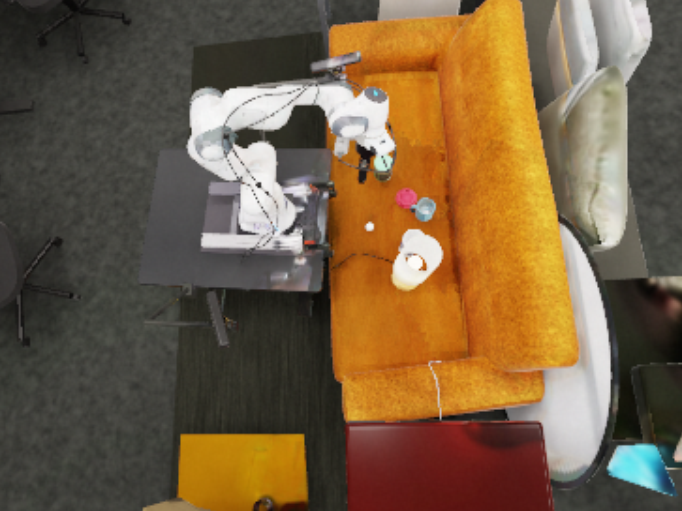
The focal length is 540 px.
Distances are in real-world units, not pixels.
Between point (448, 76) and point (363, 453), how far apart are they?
1838 millimetres

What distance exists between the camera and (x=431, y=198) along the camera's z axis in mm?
2487

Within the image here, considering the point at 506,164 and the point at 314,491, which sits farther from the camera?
the point at 314,491

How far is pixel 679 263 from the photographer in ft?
9.030

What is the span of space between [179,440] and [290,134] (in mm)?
1780

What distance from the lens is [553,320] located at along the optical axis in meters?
1.886

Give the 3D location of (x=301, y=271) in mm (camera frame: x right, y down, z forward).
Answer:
(-155, 63, 2109)

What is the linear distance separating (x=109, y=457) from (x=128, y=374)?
16.51 inches

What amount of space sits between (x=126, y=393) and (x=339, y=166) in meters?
1.616

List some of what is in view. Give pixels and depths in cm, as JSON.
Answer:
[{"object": "lamp", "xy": [404, 269], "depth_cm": 207.9}]

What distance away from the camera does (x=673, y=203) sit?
111.82 inches

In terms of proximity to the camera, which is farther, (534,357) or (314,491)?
(314,491)

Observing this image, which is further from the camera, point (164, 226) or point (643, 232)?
point (643, 232)

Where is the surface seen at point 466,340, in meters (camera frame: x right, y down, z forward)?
(0.526, 0.360, 2.332)

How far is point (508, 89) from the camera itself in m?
2.153

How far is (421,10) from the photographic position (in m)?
2.785

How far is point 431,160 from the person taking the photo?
8.355 ft

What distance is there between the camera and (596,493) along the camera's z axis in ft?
8.166
